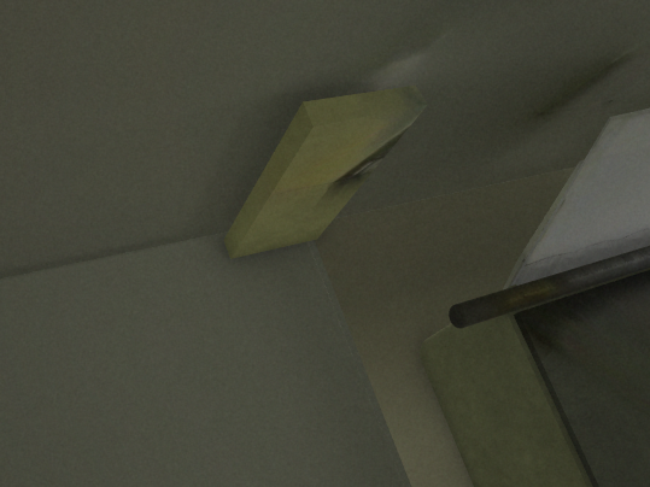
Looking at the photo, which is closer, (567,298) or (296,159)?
(296,159)

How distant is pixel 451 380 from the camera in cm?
67.7

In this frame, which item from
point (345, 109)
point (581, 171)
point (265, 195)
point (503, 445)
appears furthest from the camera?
point (503, 445)

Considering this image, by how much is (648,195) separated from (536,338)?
16.6 centimetres

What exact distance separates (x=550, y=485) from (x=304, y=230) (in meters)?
0.302

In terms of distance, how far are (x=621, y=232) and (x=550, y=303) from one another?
0.367 ft

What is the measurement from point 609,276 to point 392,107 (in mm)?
253

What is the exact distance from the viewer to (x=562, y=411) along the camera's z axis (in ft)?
1.859

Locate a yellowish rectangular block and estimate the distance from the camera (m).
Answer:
(331, 169), 0.579 m

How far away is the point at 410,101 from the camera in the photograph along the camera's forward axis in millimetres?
534

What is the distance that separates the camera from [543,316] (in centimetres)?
59.5

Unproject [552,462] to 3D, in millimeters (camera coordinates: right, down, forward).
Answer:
(178, 171, 580)

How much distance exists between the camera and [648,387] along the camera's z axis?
0.604 m

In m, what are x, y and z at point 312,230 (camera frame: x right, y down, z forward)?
(-0.011, -0.012, 0.701)

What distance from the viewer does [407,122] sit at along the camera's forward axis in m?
0.553

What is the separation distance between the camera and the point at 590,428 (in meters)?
0.567

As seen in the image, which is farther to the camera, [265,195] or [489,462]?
[489,462]

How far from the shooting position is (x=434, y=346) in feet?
2.264
